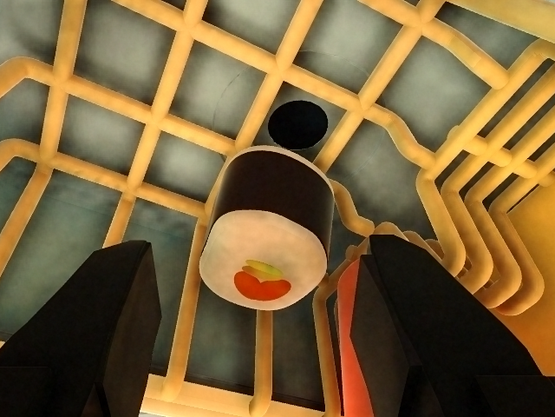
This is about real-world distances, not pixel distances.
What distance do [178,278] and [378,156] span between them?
0.244 feet

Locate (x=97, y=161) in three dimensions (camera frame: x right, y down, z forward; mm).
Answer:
(-56, -15, 137)

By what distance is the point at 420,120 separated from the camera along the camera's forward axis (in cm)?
13.2

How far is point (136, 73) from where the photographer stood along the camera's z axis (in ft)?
0.391

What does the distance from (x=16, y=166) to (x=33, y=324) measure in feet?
0.283

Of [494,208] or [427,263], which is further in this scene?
[494,208]

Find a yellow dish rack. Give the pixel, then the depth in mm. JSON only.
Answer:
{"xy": [546, 298], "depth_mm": 117}

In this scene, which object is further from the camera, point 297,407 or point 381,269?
point 297,407

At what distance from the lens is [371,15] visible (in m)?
0.112

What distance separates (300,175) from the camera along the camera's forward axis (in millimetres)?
115

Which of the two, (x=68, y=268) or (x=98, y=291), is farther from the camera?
(x=68, y=268)

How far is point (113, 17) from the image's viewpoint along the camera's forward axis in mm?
110

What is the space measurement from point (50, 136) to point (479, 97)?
12.1 cm

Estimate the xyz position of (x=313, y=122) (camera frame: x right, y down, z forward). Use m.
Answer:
(0.013, -0.031, 0.161)

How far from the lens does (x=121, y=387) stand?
7.1 cm

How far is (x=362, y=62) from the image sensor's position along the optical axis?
12.0 centimetres

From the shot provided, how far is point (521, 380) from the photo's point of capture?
0.200 feet

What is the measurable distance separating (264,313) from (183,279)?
1.15 inches
